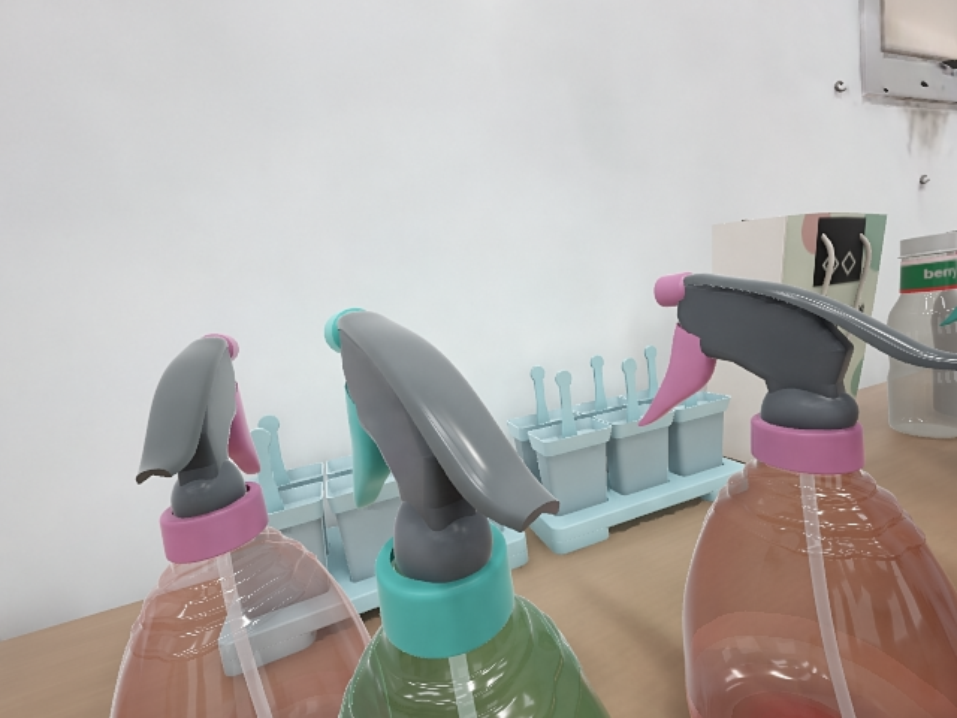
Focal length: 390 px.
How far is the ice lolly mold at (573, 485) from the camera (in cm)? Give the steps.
Actual span ≈ 5.1 cm
Opposite edges: (570, 451), (577, 511)
Span in pixels = √((577 - 570)² + (511 - 451)²) = 60 px
Depth = focal length · actual span / span in pixels = 390 · 5.1 / 60 = 33.1 cm
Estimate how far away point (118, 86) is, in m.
0.294
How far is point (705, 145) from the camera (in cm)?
49.1
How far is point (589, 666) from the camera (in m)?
0.203
